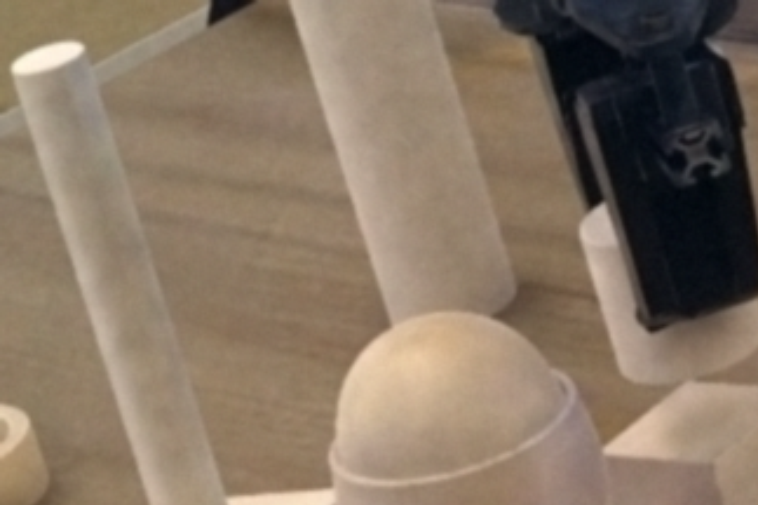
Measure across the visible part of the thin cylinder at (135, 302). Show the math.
Actual span ≈ 1.4 cm
Edges: (91, 316), (161, 294)
Apparent span = √((161 − 91)² + (316 − 294)²) = 73 px
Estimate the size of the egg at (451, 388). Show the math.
Actual span ≈ 4.0 cm
Edges: (335, 427), (544, 358)
Apparent span = √((544 − 335)² + (427 − 358)²) = 220 px
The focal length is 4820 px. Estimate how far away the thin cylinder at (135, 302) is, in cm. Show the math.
Distance = focal length × actual span ÷ apparent span = 4820 × 1.4 ÷ 73 = 92.4 cm
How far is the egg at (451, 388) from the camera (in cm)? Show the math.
Distance = focal length × actual span ÷ apparent span = 4820 × 4.0 ÷ 220 = 87.6 cm
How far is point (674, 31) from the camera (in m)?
0.836
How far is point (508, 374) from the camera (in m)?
0.862
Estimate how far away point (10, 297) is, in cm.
115.9
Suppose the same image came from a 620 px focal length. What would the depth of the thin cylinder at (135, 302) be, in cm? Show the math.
Distance = focal length × actual span ÷ apparent span = 620 × 1.4 ÷ 73 = 11.9 cm
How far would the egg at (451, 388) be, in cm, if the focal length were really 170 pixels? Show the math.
Distance = focal length × actual span ÷ apparent span = 170 × 4.0 ÷ 220 = 3.1 cm
